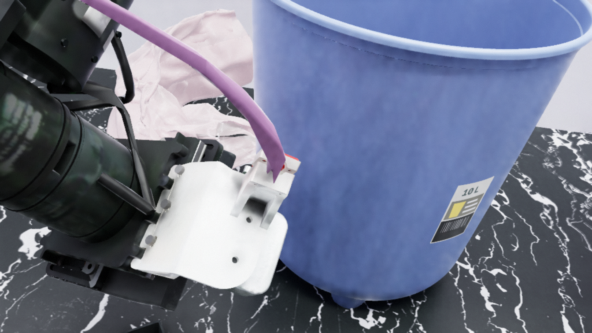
the spot at (158, 163) depth estimate - 12 inches.
distance from camera to the spot at (369, 81) - 12 inches.
measured depth of the spot at (464, 91) - 12 inches.
depth at the spot at (395, 184) - 14 inches.
